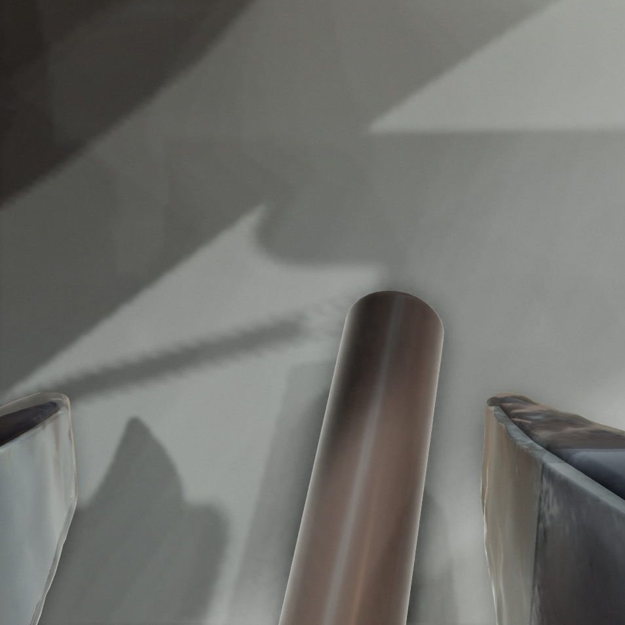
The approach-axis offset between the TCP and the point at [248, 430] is 15 mm.
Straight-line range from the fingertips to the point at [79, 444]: 29 mm.
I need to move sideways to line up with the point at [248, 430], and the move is 5 mm to the left.
